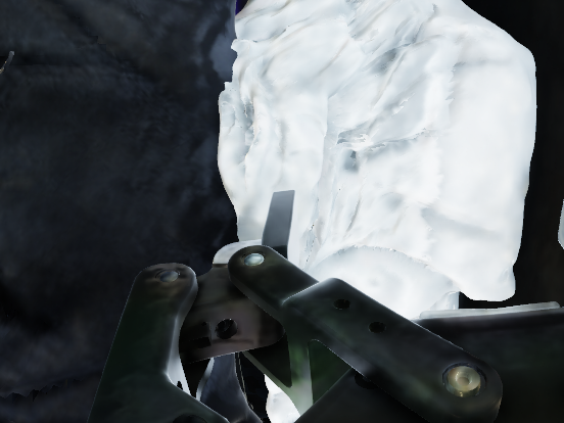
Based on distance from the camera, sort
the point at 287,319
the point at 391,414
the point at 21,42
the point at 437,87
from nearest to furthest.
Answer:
the point at 391,414 < the point at 287,319 < the point at 21,42 < the point at 437,87

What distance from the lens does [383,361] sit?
76 mm

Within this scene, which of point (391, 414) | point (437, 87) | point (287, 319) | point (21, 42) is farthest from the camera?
point (437, 87)

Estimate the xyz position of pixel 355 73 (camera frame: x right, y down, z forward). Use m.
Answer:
(0.025, -0.048, 0.174)

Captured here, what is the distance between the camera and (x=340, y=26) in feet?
0.566

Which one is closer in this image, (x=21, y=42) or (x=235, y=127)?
(x=21, y=42)

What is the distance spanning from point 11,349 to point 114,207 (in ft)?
0.189

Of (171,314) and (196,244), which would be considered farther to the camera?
(196,244)

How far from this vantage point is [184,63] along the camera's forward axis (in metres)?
0.166

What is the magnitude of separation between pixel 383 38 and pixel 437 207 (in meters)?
0.063

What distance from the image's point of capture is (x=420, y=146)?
0.172 m

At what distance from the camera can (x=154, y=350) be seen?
88mm

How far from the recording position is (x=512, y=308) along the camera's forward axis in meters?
0.095

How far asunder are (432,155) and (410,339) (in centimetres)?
10.3

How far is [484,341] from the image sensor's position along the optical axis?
8.7 centimetres

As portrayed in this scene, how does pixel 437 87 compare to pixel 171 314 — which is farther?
pixel 437 87

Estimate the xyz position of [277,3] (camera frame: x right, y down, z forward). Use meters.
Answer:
(-0.003, -0.079, 0.187)

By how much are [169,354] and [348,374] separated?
3.2 centimetres

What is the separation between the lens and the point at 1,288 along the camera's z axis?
147 mm

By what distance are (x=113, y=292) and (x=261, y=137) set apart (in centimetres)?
7.0

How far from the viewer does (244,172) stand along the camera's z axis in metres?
0.174

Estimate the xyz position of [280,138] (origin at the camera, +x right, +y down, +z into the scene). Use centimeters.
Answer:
(-0.1, -2.4, 16.8)

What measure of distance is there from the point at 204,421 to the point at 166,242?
0.105 meters
